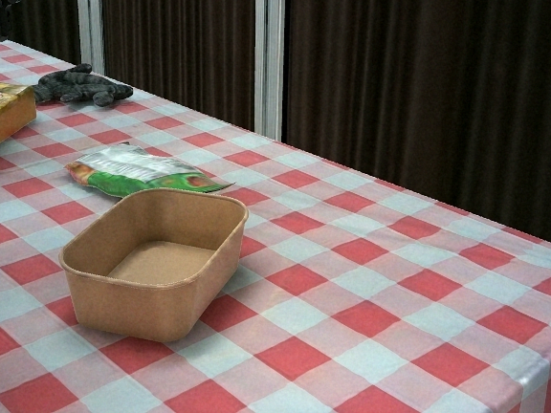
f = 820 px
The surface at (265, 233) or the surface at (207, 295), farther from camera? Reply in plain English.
The surface at (265, 233), by depth.
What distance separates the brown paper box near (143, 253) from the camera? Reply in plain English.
Somewhere near 72.8 centimeters.
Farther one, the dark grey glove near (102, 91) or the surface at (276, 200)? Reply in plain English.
That's the dark grey glove near (102, 91).
